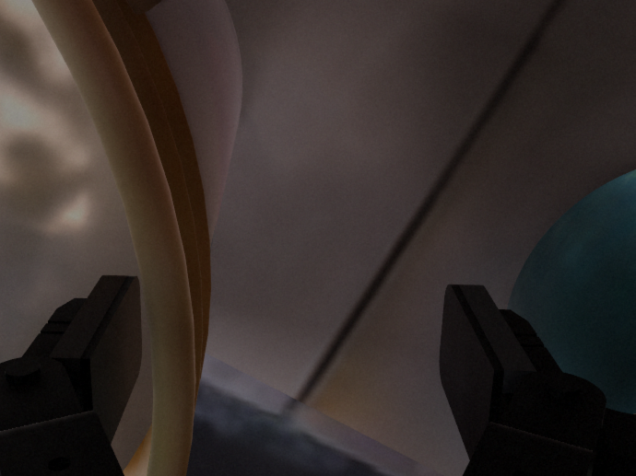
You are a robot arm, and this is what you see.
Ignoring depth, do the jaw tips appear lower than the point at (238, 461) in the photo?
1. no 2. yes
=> 1. no
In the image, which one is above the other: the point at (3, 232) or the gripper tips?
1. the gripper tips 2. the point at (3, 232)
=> 2. the point at (3, 232)
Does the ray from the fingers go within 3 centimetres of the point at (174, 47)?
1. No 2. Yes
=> 1. No
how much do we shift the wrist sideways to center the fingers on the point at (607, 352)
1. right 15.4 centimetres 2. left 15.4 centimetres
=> 1. right 15.4 centimetres
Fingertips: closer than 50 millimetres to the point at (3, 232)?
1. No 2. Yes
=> 1. No
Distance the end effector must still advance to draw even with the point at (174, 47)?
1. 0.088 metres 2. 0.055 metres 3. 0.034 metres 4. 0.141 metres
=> 1. 0.088 metres
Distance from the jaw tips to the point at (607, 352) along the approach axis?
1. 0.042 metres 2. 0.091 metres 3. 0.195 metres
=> 3. 0.195 metres
